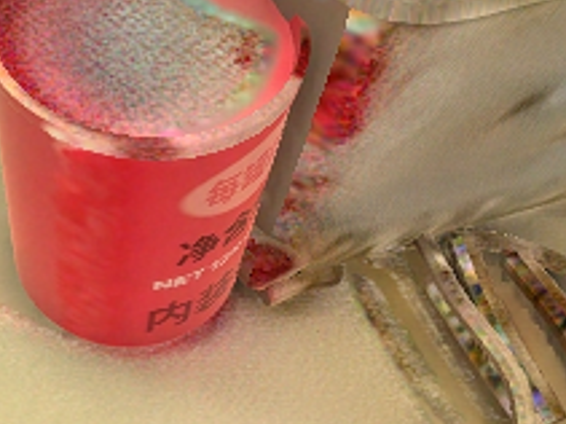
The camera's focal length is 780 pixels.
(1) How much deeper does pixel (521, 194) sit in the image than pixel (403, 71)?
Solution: Depth difference is 0.078 meters.
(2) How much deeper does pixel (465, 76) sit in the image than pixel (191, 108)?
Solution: Depth difference is 0.028 meters.
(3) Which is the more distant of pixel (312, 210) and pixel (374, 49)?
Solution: Pixel (312, 210).
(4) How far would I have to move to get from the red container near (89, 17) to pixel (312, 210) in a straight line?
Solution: Approximately 0.081 meters.
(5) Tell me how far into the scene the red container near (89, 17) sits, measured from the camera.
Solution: Around 0.171 meters.
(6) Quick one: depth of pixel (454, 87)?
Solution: Somewhere near 0.191 meters.
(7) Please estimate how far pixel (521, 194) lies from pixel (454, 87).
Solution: I'd say 0.077 meters.
